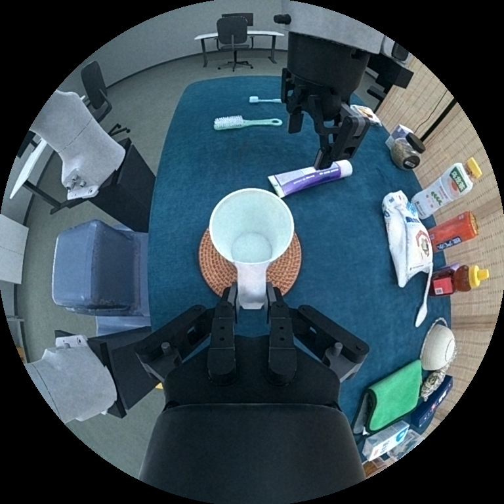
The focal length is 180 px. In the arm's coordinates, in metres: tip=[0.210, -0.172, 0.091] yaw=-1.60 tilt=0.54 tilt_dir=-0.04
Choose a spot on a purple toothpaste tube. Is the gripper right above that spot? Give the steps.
Purple toothpaste tube: pixel (296, 182)
Spot straight below the gripper: (251, 294)
Gap right in the image: about 0.075 m
Gap up in the image: about 0.183 m
Image right, in the arm's axes = (cos(yaw), sin(yaw)) = (cos(-1.60), sin(-1.60)) = (-0.029, -1.000)
Image up, in the arm's axes = (-sin(yaw), cos(yaw)) = (1.000, -0.029)
Move = gap right * image right + gap up * image up = 0.075 * (-0.029, -1.000) + 0.183 * (1.000, -0.029) = (0.181, -0.080) m
New position = tip + move = (0.210, -0.172) + (0.181, -0.080) = (0.391, -0.252) m
Length of the move = sqrt(0.181^2 + (-0.080)^2) = 0.198 m
Lined up (within 0.02 m)? 0.198 >= 0.02, so no
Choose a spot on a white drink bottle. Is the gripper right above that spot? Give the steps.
White drink bottle: pixel (440, 189)
Spot straight below the gripper: (251, 294)
Gap right in the image: about 0.399 m
Gap up in the image: about 0.179 m
Image right, in the arm's axes = (cos(yaw), sin(yaw)) = (cos(-1.60), sin(-1.60)) = (-0.029, -1.000)
Image up, in the arm's axes = (-sin(yaw), cos(yaw)) = (1.000, -0.029)
Move = gap right * image right + gap up * image up = 0.399 * (-0.029, -1.000) + 0.179 * (1.000, -0.029) = (0.167, -0.404) m
New position = tip + move = (0.210, -0.172) + (0.167, -0.404) = (0.377, -0.576) m
Length of the move = sqrt(0.167^2 + (-0.404)^2) = 0.437 m
Lined up (within 0.02 m)? 0.437 >= 0.02, so no
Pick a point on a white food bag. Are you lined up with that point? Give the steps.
White food bag: pixel (415, 241)
Spot straight below the gripper: (251, 294)
Gap right in the image: about 0.297 m
Gap up in the image: about 0.073 m
Image right, in the arm's axes = (cos(yaw), sin(yaw)) = (cos(-1.60), sin(-1.60)) = (-0.029, -1.000)
Image up, in the arm's axes = (-sin(yaw), cos(yaw)) = (1.000, -0.029)
Move = gap right * image right + gap up * image up = 0.297 * (-0.029, -1.000) + 0.073 * (1.000, -0.029) = (0.064, -0.299) m
New position = tip + move = (0.210, -0.172) + (0.064, -0.299) = (0.274, -0.471) m
Length of the move = sqrt(0.064^2 + (-0.299)^2) = 0.306 m
Lined up (within 0.02 m)? 0.306 >= 0.02, so no
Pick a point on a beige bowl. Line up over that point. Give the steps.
Beige bowl: pixel (432, 333)
Spot straight below the gripper: (251, 294)
Gap right in the image: about 0.410 m
Gap up in the image: about -0.126 m
Image right, in the arm's axes = (cos(yaw), sin(yaw)) = (cos(-1.60), sin(-1.60)) = (-0.029, -1.000)
Image up, in the arm's axes = (-sin(yaw), cos(yaw)) = (1.000, -0.029)
Move = gap right * image right + gap up * image up = 0.410 * (-0.029, -1.000) + (-0.126) * (1.000, -0.029) = (-0.138, -0.406) m
New position = tip + move = (0.210, -0.172) + (-0.138, -0.406) = (0.072, -0.578) m
Length of the move = sqrt((-0.138)^2 + (-0.406)^2) = 0.429 m
Lined up before moving (within 0.02 m)? 0.429 >= 0.02, so no
